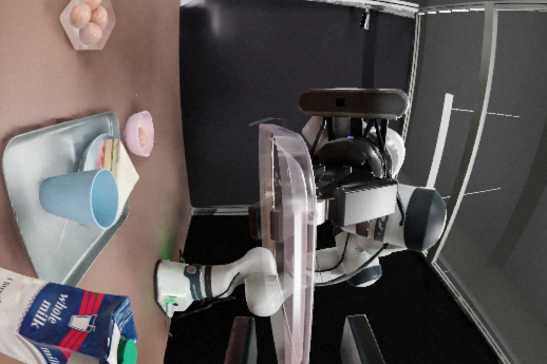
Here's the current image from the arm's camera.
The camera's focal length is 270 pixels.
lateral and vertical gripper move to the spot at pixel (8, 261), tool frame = Left 0.337m, down 0.079m
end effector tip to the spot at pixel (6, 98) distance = 0.384m
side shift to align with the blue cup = Left 0.265m
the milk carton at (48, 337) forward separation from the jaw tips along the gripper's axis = 0.017m
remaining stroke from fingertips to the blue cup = 0.175m
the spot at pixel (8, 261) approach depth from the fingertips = 0.088m
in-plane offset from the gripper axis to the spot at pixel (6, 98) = Left 0.342m, up 0.115m
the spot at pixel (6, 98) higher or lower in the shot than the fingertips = Higher
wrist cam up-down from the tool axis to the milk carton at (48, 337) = Down 0.077m
